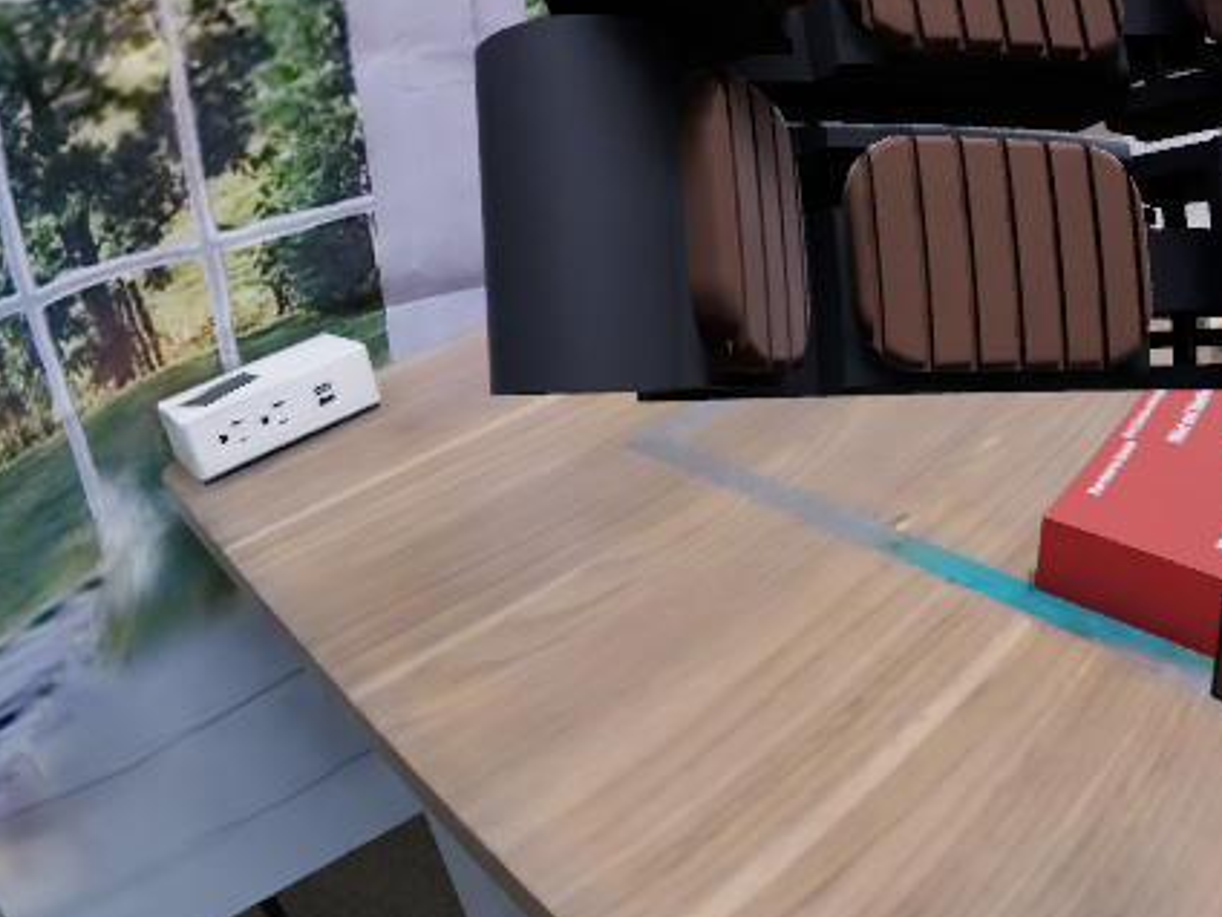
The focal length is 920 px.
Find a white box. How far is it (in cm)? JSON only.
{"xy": [338, 373], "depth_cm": 61.4}
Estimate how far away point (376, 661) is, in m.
0.381
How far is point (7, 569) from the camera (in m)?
0.576
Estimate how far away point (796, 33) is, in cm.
6.2
